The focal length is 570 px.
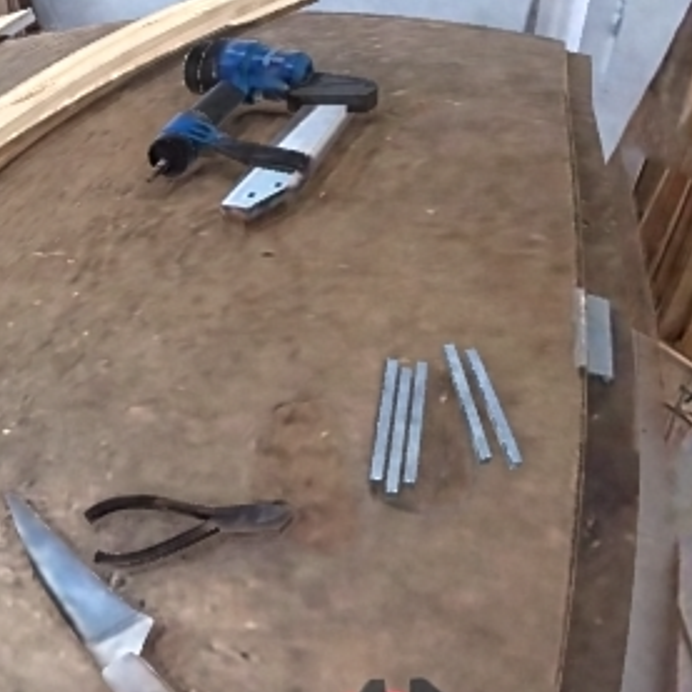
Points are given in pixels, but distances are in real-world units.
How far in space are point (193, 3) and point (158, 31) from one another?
7.33 inches

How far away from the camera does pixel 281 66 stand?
0.734m

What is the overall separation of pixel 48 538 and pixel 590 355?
0.492 meters

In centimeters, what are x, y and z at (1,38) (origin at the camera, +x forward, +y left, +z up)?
(128.2, 97.0, 91.0)

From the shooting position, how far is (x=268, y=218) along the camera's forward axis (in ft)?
1.994

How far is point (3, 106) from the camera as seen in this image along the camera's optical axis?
0.770 m

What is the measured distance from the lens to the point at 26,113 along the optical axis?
0.741 meters

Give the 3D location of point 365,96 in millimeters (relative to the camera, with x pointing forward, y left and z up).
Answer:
(723, -24, 336)

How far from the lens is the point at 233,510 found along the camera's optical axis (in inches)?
15.00

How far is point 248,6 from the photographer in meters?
1.090

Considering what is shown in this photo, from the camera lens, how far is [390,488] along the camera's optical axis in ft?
1.285

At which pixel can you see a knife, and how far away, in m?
(71,578), 0.349 m

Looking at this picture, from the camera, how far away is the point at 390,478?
1.302 feet

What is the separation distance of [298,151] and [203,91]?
261mm

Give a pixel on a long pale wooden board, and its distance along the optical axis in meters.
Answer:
(16, 116), 0.731 meters

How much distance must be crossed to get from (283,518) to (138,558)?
0.106m

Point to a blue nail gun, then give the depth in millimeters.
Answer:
(331, 111), 721 millimeters
